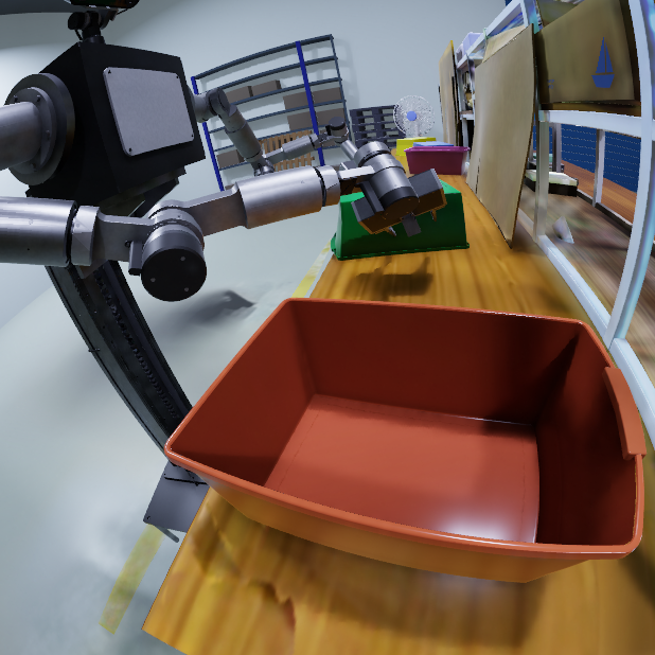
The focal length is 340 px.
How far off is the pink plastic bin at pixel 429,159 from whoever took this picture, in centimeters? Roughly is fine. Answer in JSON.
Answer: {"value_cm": 152}
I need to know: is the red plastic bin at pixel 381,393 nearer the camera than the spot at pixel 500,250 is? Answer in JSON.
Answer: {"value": true}
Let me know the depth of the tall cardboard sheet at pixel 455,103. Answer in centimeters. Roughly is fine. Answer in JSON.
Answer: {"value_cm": 156}
